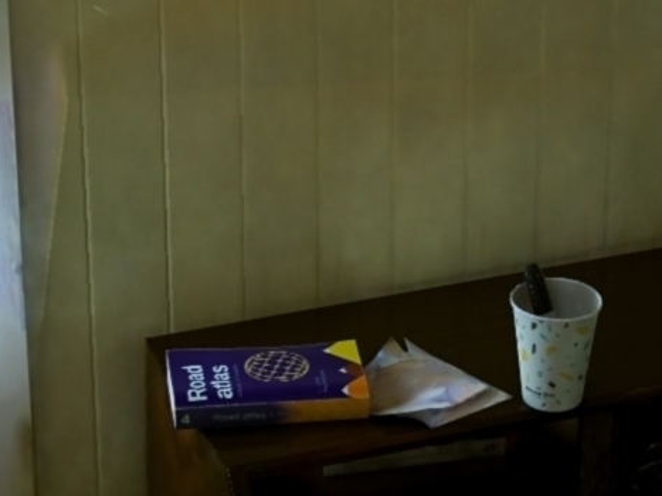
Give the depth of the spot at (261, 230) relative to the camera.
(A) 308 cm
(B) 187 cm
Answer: (A)
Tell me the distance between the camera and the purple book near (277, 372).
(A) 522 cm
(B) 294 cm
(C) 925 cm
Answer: (B)
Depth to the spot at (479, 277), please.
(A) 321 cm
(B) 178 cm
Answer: (A)
